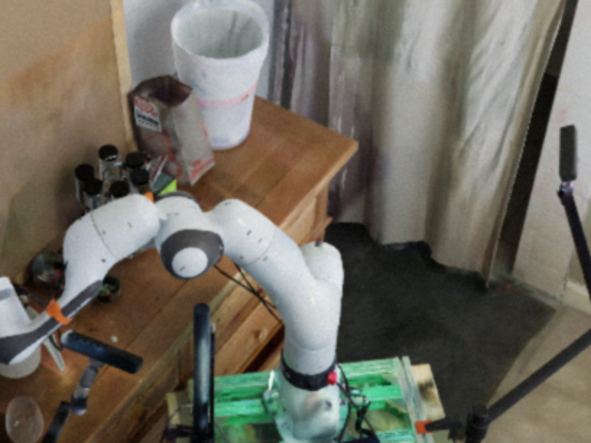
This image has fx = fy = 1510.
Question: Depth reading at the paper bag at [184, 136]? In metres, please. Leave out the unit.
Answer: 3.57

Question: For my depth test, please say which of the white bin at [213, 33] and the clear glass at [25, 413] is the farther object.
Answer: white bin

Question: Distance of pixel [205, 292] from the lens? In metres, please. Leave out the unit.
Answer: 3.46

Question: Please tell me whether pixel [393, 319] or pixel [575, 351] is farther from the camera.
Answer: pixel [393, 319]

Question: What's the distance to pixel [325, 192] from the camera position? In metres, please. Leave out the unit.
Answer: 3.93

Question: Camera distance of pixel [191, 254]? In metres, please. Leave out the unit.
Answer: 2.85

